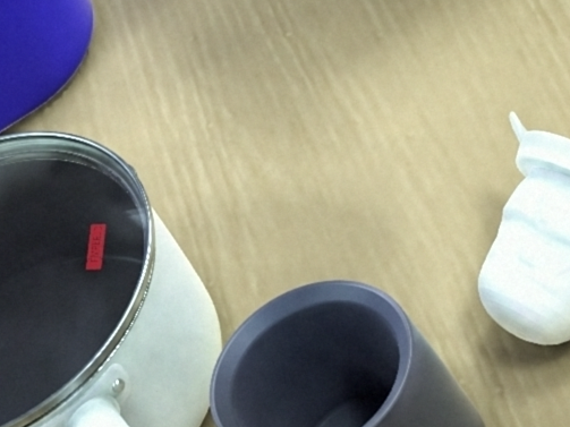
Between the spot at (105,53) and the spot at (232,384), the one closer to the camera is the spot at (232,384).
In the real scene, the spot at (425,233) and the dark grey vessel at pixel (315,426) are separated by 11 centimetres, point to point.
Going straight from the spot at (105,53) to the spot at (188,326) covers 24 centimetres.
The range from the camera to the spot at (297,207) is 121 centimetres.
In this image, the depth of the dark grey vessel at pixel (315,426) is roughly 110 centimetres.
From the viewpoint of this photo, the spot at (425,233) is 117 centimetres away.
